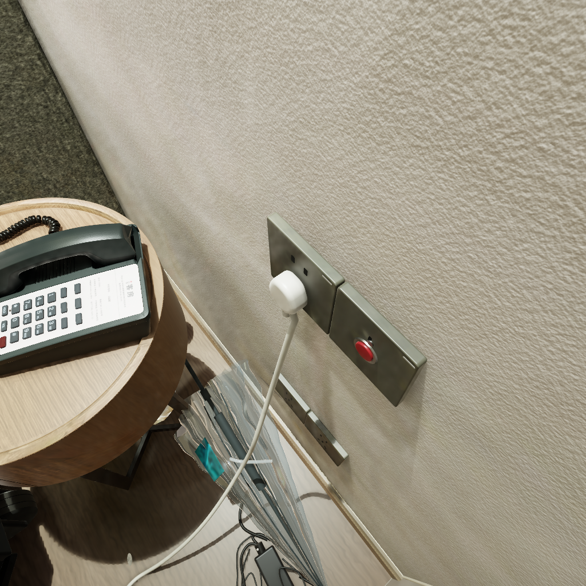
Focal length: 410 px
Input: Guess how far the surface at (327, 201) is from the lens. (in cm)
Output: 26.3 cm
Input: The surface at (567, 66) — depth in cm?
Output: 11.8 cm
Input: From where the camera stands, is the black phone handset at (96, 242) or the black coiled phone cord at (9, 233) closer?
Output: the black phone handset
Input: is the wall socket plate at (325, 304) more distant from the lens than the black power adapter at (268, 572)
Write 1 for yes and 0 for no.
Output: 0
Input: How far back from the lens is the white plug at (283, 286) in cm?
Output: 34.0 cm
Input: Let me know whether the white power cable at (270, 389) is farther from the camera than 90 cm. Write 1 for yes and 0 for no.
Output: 0
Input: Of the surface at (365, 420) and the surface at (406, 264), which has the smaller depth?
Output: the surface at (406, 264)
